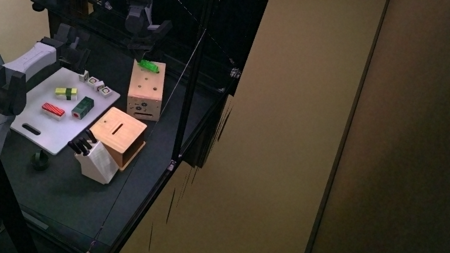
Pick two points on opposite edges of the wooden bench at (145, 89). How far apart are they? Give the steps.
Physical size ~ 12.6 cm
Opposite edges: (129, 87), (162, 92)
Size in pixels = sqrt((162 - 129)**2 + (92 - 87)**2) = 33 px
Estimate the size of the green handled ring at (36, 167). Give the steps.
Physical size ~ 6.5 cm
Opposite edges: (33, 154), (47, 168)
Size in pixels = sqrt((47 - 33)**2 + (168 - 154)**2) = 20 px
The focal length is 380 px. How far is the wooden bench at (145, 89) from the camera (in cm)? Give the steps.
Distance from the camera = focal length * physical size / size in pixels = 380 * 12.6 / 33 = 145.1 cm
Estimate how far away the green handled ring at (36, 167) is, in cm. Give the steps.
Distance from the camera = focal length * physical size / size in pixels = 380 * 6.5 / 20 = 123.5 cm
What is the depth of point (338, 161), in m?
2.495
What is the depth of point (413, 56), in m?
2.040
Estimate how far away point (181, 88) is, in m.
1.663
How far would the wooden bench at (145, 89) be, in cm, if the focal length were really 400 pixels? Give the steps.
Distance from the camera = focal length * physical size / size in pixels = 400 * 12.6 / 33 = 152.7 cm
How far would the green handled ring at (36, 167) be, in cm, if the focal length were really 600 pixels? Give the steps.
Distance from the camera = focal length * physical size / size in pixels = 600 * 6.5 / 20 = 195.0 cm
